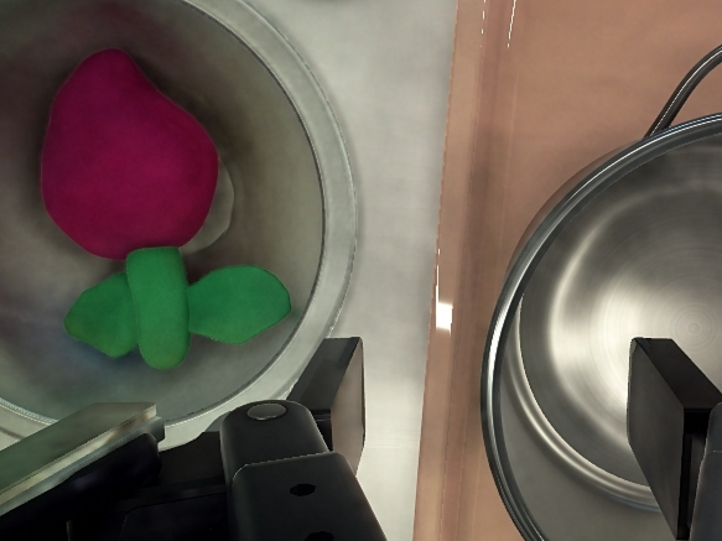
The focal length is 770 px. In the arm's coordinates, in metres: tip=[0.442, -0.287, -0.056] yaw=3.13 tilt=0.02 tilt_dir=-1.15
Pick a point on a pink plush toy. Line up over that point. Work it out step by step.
Pink plush toy: at (117, 124)
Going straight down, the gripper lands at: (494, 360)
Gap right in the picture ≈ -0.124 m
Gap up in the picture ≈ 0.048 m
Picture right, in the arm's axes = (cos(yaw), sin(yaw)) = (cos(3.13), sin(3.13)) = (-1.000, 0.012)
Picture up, in the arm's axes = (-sin(yaw), cos(yaw)) = (-0.012, -1.000)
Move = gap right · picture right + gap up · picture up = -0.124 · (-1.000, 0.012) + 0.048 · (-0.012, -1.000) = (0.123, -0.049) m
Goal = tip + move = (0.442, -0.287) + (0.123, -0.049) = (0.565, -0.336) m
Distance to move = √(0.123² + (-0.049)²) = 0.132 m
Lined up before the move (within 0.02 m)? 0.132 ≥ 0.02, so no
